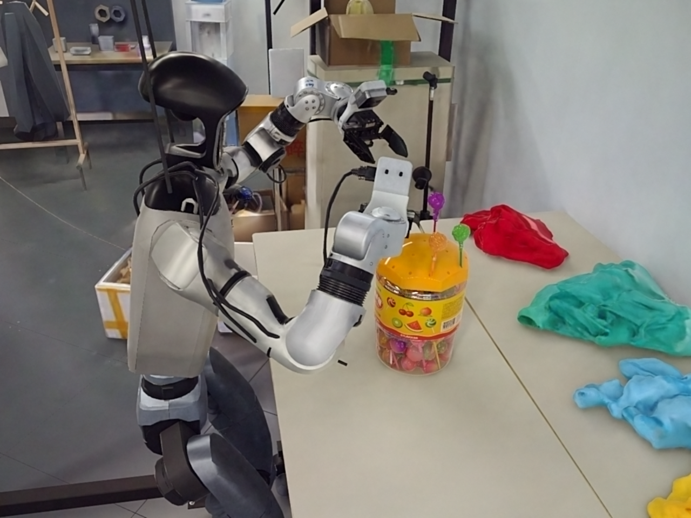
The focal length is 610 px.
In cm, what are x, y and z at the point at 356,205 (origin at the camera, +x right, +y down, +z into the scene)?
(3.8, -18.6, 210.2)

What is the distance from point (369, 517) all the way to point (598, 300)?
2.031 ft

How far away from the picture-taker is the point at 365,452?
34.31 inches

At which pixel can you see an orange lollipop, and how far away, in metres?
[440, 239], 0.874 metres

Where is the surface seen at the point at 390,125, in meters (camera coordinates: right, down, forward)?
(0.141, -0.419, 1.902)

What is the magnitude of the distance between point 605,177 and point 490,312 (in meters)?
0.505

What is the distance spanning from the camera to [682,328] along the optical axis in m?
1.058

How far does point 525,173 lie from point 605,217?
39.9cm

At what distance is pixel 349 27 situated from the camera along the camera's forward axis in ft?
5.437

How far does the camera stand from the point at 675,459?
2.875 ft

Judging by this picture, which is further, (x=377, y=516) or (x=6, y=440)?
(x=6, y=440)

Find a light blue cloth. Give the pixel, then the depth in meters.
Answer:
(643, 406), 0.914 meters

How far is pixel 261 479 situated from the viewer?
105.4 centimetres

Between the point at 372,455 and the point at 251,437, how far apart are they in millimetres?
476

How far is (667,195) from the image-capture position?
4.071 ft

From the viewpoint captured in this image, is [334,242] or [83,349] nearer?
[334,242]

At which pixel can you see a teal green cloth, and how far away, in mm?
(630,293), 1129 mm

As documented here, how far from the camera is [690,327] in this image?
1056mm

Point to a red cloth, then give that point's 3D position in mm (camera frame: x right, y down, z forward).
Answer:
(508, 224), at (367, -79, 1368)

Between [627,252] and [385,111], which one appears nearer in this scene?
[627,252]

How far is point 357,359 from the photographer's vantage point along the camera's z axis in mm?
1055
